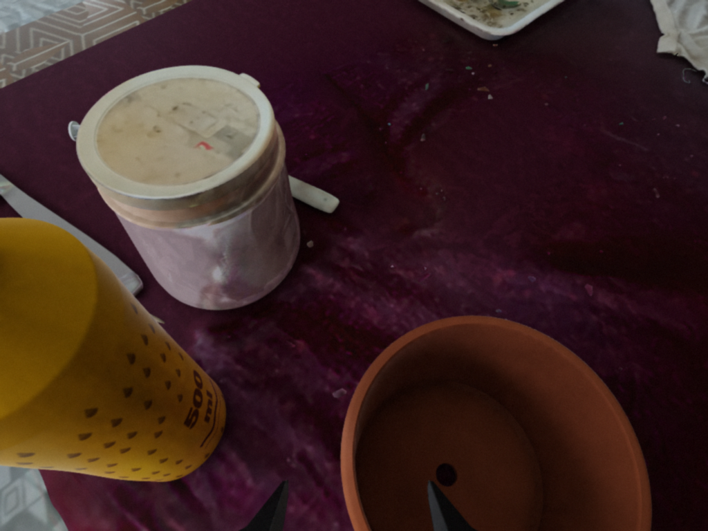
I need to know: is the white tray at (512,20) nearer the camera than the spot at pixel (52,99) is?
No.

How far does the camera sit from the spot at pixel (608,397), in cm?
18.2 cm.

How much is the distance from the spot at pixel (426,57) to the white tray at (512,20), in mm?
109 mm.

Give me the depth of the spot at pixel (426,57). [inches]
17.3 in.

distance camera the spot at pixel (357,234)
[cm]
33.5 cm.

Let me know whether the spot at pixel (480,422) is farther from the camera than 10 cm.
Yes.

